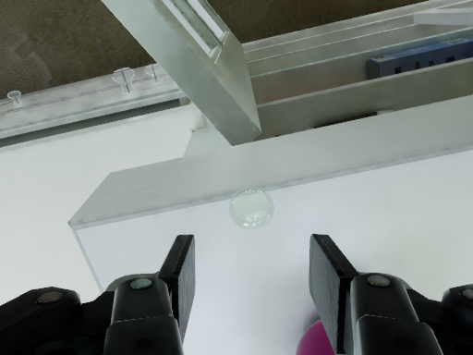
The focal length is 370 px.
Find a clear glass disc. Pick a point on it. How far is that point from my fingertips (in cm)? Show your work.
Where the fingertips would meet: pixel (251, 261), depth ≈ 13.2 cm
Clear glass disc: pixel (255, 212), depth ≈ 15.3 cm
Ahead = object depth − fingertip depth = 15.3 − 13.2 = 2.1 cm
Right of the fingertips ≈ 0.2 cm
Down from the fingertips ≈ -1.5 cm
Total distance = √(ahead² + right² + down²) = √(2.1² + 0.2² + (-1.5)²) = 2.6 cm
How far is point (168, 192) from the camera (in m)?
0.172
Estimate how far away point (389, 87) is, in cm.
52.4
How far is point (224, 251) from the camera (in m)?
0.171
